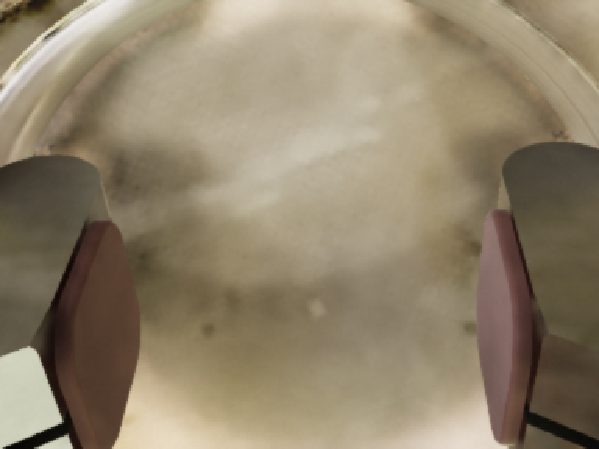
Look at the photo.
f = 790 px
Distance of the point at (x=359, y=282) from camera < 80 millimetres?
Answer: No
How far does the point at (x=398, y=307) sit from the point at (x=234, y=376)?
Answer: 38 millimetres
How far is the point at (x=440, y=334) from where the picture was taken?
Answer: 165 millimetres
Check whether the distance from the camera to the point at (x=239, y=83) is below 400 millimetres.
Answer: Yes
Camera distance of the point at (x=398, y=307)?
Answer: 164 millimetres
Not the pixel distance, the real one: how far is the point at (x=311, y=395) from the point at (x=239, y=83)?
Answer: 67 millimetres
